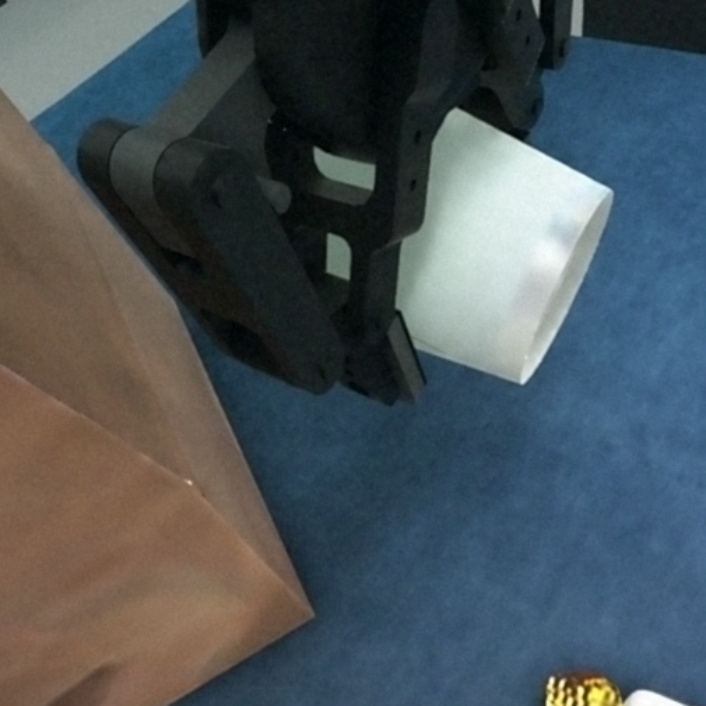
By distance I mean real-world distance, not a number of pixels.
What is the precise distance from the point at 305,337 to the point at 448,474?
0.602ft

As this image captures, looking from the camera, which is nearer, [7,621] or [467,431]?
[7,621]

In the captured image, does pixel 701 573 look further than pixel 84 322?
Yes

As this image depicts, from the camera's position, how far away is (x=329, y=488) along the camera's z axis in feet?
0.988

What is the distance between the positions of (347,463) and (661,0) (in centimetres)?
50.8

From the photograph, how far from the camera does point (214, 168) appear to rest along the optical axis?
93mm

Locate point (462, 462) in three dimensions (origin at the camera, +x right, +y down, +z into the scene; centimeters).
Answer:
(4.9, 4.9, 29.3)

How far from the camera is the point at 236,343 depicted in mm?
138

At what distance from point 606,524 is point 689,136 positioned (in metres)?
0.250

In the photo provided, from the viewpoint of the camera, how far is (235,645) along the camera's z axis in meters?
0.253

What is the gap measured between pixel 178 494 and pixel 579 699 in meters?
0.142

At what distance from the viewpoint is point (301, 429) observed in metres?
0.324

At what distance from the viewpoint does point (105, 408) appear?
167 mm

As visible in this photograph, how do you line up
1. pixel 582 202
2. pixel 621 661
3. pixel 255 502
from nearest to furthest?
1. pixel 582 202
2. pixel 621 661
3. pixel 255 502

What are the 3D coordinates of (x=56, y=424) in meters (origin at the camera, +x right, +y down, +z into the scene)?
(-0.065, 0.016, 0.152)

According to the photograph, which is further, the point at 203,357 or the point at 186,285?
the point at 203,357

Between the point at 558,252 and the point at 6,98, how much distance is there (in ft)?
0.832

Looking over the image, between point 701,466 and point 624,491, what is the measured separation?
34 millimetres

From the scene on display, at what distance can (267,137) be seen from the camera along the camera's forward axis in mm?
137

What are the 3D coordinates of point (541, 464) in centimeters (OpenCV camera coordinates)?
(8.2, 4.9, 28.3)

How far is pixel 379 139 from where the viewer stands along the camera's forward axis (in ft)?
0.399

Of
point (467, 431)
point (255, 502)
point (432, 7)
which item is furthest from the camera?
point (467, 431)

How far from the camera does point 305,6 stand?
3.87 inches
